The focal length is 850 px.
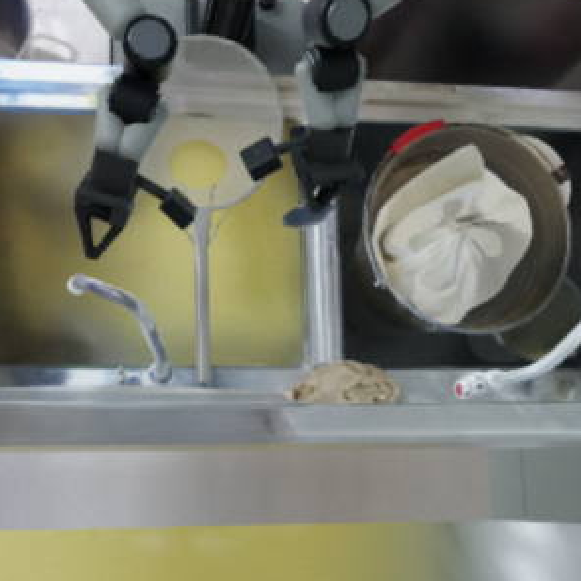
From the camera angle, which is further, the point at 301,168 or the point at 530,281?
the point at 530,281

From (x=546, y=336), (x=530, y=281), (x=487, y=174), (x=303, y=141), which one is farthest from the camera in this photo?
(x=546, y=336)

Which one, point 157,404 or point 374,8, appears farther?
point 374,8

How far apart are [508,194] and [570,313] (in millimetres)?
398

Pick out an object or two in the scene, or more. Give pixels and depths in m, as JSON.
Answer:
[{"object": "white tap spout", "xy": [566, 348], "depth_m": 1.145}, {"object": "sink basin", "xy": [83, 109], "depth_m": 1.355}]

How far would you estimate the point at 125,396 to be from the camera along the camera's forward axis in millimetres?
833

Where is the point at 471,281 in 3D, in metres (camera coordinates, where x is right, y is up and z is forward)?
(0.270, 0.011, 1.322)

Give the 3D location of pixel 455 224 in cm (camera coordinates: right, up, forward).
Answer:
(24.3, 9.6, 131.3)

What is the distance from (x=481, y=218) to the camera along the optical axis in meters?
1.285

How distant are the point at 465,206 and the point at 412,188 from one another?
3.50 inches

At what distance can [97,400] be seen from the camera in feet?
2.689

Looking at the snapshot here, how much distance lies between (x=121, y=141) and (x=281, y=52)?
1.148 m

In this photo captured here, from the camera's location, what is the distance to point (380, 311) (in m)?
1.433

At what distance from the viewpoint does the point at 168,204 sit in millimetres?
1036

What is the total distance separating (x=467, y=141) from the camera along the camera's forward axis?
1368mm

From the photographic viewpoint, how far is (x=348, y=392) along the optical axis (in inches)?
50.79

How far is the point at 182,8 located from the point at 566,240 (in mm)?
1105

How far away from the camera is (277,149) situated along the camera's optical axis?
3.546 ft
